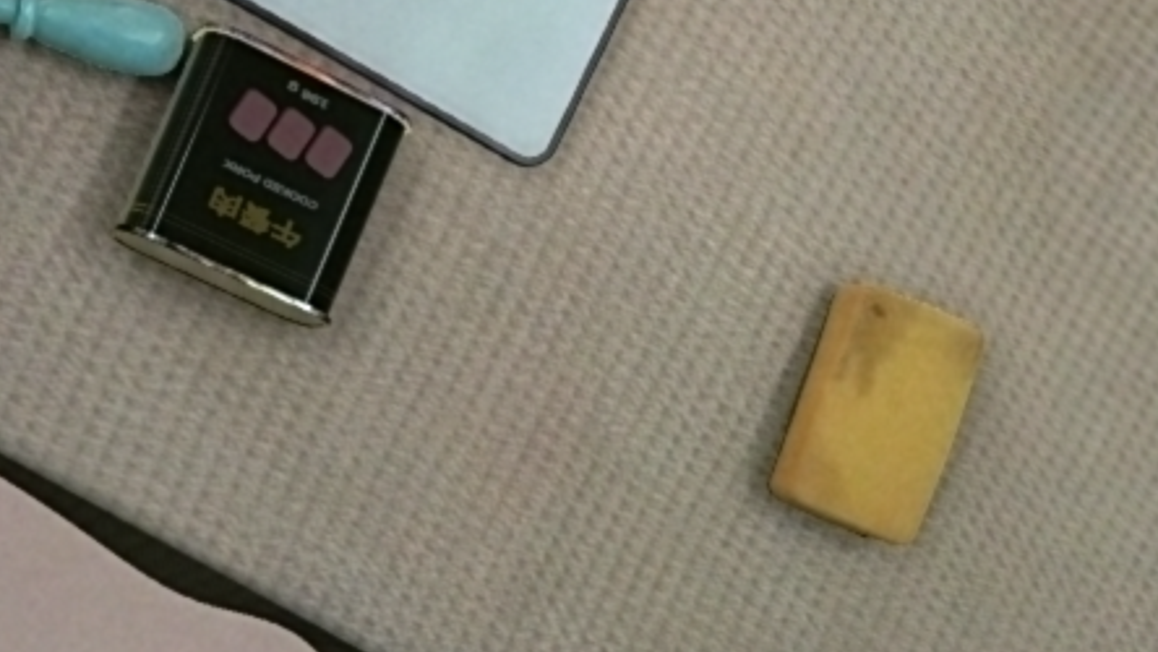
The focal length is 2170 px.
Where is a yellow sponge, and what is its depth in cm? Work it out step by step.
Position in the image: (888, 371)
Edges: (838, 526), (913, 300)
Apparent size = √((913 - 838)² + (526 - 300)²) = 238 px
Real size ≈ 10.9 cm
Distance from the camera = focal length · real size / apparent size = 2170 · 10.9 / 238 = 99.4 cm
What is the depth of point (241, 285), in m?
0.881
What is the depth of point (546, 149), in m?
0.954
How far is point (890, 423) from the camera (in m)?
0.984
